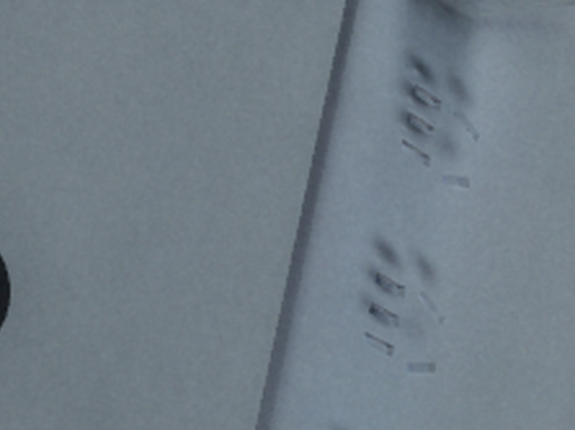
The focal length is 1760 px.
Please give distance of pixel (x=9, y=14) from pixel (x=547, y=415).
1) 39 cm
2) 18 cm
2)
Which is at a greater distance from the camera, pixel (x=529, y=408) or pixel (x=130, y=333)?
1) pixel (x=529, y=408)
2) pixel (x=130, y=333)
1)
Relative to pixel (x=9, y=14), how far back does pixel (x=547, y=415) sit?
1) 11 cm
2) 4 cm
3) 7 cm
1)
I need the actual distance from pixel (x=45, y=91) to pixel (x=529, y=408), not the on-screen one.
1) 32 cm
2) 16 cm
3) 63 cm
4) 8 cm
2)
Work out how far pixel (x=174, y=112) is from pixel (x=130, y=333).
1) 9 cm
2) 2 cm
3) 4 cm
3)
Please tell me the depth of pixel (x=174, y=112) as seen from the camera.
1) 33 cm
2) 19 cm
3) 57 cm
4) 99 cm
1)
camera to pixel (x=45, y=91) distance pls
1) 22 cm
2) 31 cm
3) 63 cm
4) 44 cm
2)
